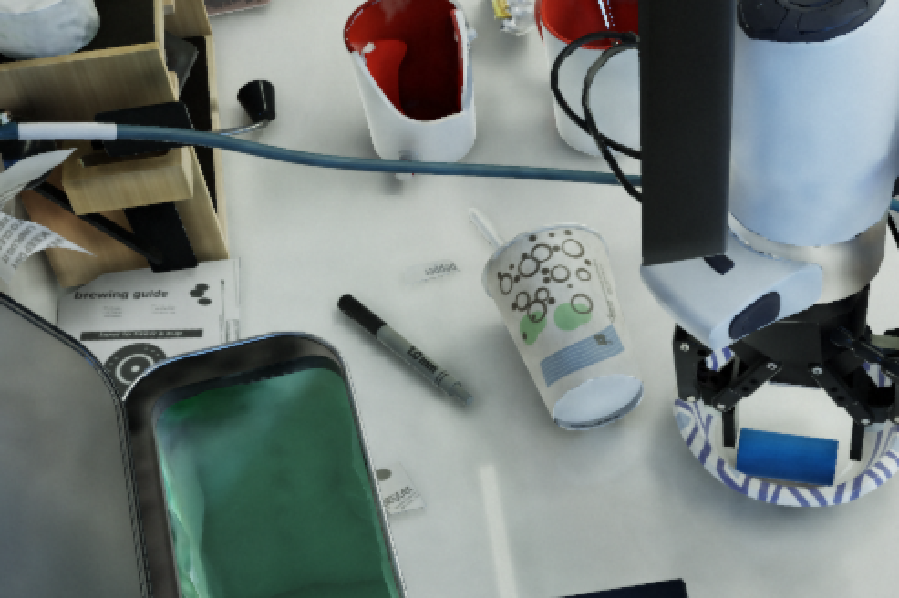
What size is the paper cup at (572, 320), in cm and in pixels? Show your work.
Real span ≈ 13.5 cm
Endpoints: (527, 229), (621, 417)
Span in the image = √((621 - 527)² + (417 - 229)²) = 210 px
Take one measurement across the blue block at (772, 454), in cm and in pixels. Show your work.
Real span ≈ 6.1 cm
Endpoints: (736, 450), (836, 463)
Span in the image = √((836 - 736)² + (463 - 450)²) = 101 px
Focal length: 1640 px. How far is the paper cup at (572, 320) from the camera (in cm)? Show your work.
Distance from the camera = focal length × real span / span in the image = 1640 × 13.5 / 210 = 105.4 cm
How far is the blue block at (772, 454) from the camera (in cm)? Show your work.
Distance from the camera = focal length × real span / span in the image = 1640 × 6.1 / 101 = 99.0 cm
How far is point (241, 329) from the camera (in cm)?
112.4
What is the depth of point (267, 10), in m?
1.353
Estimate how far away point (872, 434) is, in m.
1.039
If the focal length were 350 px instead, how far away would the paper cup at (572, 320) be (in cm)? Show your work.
Distance from the camera = focal length × real span / span in the image = 350 × 13.5 / 210 = 22.5 cm
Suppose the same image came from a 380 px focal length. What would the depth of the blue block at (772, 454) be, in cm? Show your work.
Distance from the camera = focal length × real span / span in the image = 380 × 6.1 / 101 = 23.0 cm
